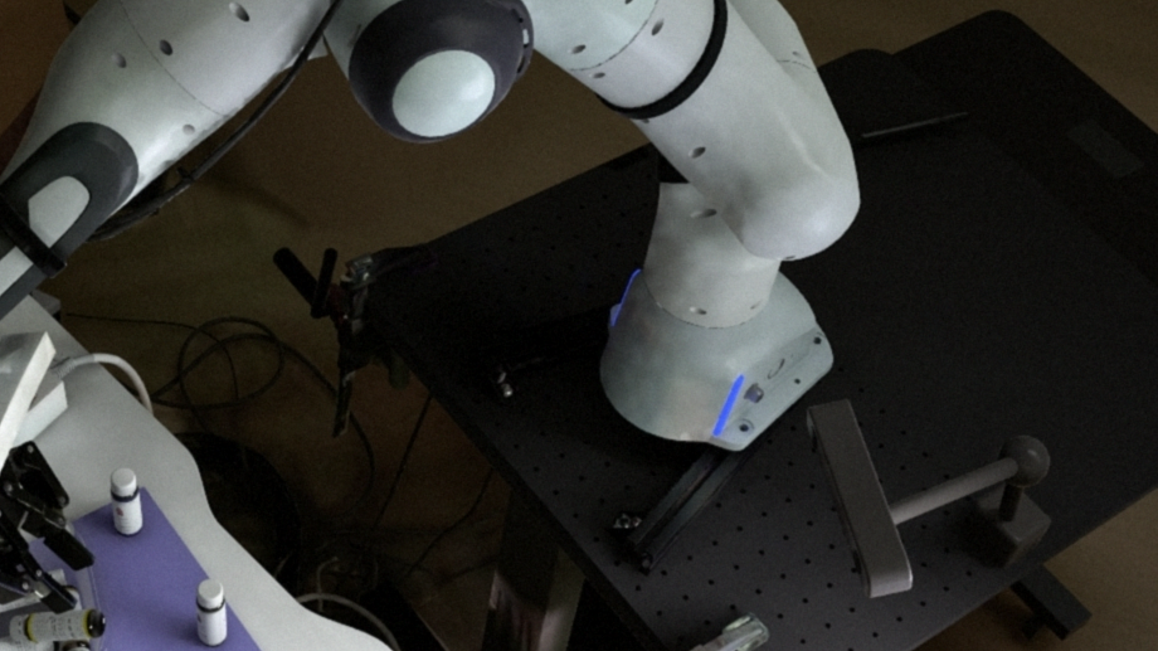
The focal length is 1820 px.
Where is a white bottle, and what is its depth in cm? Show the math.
Pixel: (47, 625)
Edges: (24, 628), (105, 622)
Size in the image = √((105 − 24)² + (628 − 622)²) = 81 px
Physical size ≈ 6.6 cm
Distance = focal length × physical size ÷ size in the image = 1820 × 6.6 ÷ 81 = 148.3 cm
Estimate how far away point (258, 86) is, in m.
1.17
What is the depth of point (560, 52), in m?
1.24
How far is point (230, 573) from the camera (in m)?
1.59
